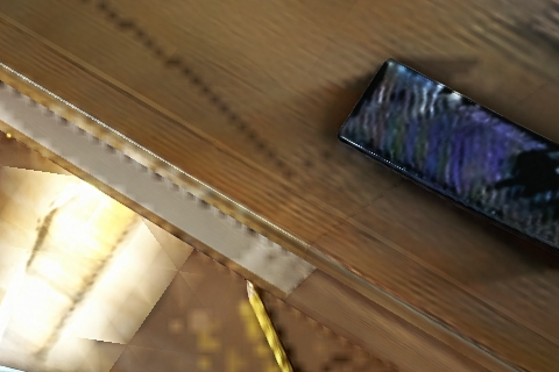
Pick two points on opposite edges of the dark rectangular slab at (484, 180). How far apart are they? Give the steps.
True size ≈ 6.5 cm
Endpoints: (469, 212), (514, 122)
Apparent size = sqrt((514 - 469)^2 + (212 - 122)^2) = 101 px
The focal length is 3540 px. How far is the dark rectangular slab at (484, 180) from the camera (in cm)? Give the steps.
Depth = focal length * true size / apparent size = 3540 * 6.5 / 101 = 227.8 cm
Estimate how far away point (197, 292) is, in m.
2.61
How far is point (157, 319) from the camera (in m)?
2.60
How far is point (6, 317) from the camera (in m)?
2.60
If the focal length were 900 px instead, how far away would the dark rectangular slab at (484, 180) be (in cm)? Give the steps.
Depth = focal length * true size / apparent size = 900 * 6.5 / 101 = 57.9 cm
